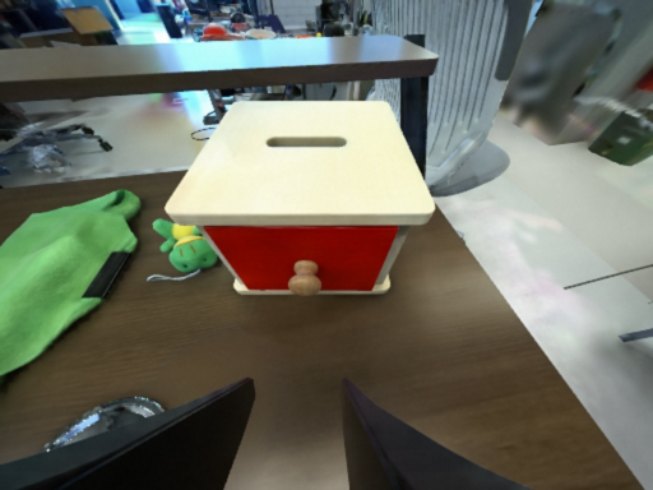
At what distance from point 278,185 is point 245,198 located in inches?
0.80

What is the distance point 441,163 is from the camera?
1.998ft

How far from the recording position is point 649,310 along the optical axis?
91.8cm

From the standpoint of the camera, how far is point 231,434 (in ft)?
0.23

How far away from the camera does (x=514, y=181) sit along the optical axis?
145.9 centimetres

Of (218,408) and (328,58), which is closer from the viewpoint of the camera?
(218,408)

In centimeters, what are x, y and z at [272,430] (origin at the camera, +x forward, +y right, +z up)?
(14.0, -3.7, -12.6)

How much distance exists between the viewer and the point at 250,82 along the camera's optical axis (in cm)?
20.9

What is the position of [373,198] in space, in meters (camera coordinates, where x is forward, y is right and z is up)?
(0.115, 0.026, 0.026)

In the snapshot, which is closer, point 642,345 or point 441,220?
point 441,220

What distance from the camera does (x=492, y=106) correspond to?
473 mm

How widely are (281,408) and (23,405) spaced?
18.5cm

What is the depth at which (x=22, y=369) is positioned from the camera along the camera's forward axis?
161mm

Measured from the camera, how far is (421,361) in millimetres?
164

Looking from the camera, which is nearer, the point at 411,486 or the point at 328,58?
the point at 411,486

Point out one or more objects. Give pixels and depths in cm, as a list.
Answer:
- green cloth (41,253): 19.4 cm
- wooden box (319,161): 13.6 cm
- green doll (188,248): 19.2 cm

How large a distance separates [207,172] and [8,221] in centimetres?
34.2

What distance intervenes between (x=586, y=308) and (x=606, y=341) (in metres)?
0.14
